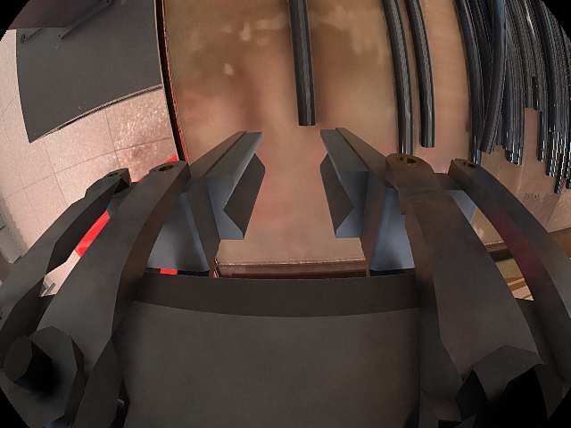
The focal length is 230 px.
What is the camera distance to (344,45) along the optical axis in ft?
0.345

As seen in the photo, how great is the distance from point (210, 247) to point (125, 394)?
0.152 feet

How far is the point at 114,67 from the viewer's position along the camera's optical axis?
10.81 inches

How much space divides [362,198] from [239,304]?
0.047 m

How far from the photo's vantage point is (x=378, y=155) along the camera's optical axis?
0.209 feet

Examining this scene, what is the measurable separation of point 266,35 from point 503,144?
18.2cm

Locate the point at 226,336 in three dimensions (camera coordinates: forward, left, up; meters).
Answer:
(0.019, 0.006, -0.012)

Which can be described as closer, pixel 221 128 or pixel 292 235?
pixel 221 128

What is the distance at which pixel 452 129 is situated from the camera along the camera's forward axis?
124mm

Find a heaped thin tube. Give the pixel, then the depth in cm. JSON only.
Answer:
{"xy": [472, 59], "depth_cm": 8.9}

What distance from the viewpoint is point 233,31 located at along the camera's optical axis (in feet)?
0.336

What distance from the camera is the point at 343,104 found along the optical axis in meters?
0.125

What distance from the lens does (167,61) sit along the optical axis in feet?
0.362

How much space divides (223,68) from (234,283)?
13.4 centimetres

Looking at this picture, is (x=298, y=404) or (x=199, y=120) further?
(x=199, y=120)

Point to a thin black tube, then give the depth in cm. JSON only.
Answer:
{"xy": [300, 16], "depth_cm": 8.9}

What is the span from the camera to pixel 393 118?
0.126 metres

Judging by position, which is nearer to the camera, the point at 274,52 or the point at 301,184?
the point at 274,52

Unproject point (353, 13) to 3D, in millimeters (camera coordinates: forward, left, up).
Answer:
(93, -39, 116)
